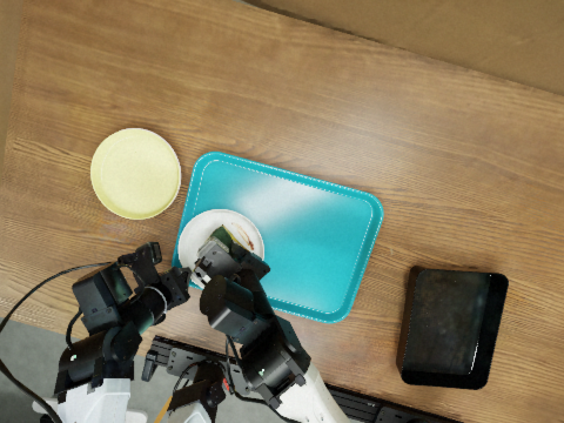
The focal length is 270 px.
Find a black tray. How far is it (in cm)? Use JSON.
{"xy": [460, 356], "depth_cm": 61.9}
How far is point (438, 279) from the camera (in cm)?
59.3
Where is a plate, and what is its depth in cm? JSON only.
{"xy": [142, 162], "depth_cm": 57.4}
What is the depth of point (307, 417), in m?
0.33
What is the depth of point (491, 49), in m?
0.46
